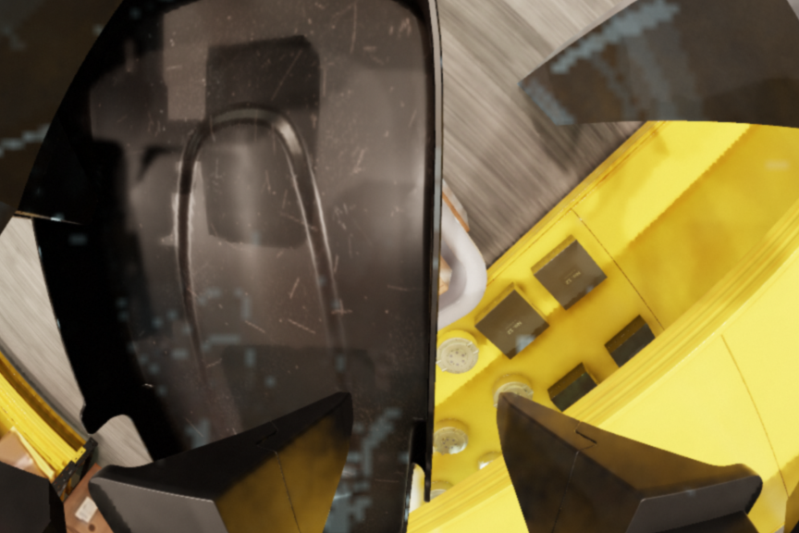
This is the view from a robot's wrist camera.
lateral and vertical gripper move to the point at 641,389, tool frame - 19.9 centimetres right, then 11.4 centimetres down
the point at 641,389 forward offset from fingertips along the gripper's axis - 18.0 centimetres
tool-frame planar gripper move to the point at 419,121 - 0.2 centimetres left, then 8.1 centimetres up
